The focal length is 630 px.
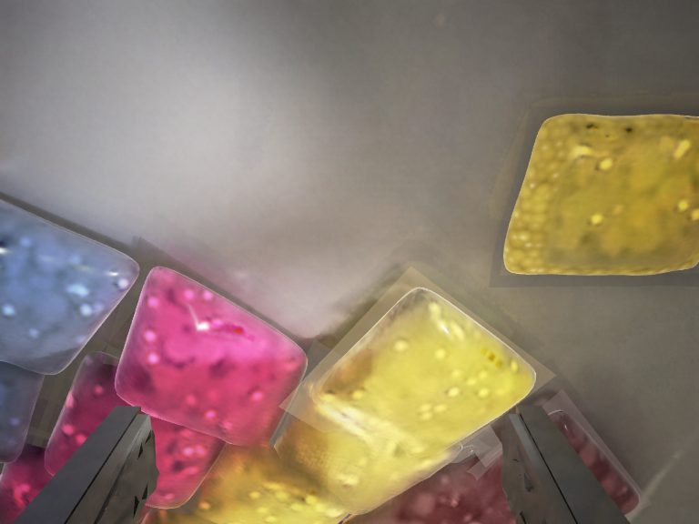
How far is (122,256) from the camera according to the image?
0.157 meters

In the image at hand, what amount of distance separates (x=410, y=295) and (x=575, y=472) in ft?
0.235

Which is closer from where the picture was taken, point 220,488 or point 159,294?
point 159,294

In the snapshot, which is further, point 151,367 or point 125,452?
point 151,367

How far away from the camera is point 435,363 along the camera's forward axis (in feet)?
0.514

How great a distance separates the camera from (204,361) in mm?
162

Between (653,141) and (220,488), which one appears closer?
(653,141)

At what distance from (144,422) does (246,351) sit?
2.34 inches

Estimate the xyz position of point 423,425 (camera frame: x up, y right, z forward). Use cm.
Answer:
(-4.6, 2.1, 17.5)

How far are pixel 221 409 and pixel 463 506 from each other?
8.4cm

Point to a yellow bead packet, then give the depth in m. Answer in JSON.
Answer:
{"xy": [571, 197], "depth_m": 0.138}

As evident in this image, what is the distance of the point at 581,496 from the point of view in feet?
0.282

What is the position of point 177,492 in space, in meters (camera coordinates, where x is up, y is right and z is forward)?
(-0.071, -0.053, 0.192)

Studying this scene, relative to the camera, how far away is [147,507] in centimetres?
20.6

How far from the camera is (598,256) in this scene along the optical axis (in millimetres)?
144

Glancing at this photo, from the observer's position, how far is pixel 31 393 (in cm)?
17.4

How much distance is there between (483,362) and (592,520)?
0.261 feet

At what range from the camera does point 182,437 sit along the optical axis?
0.178 metres
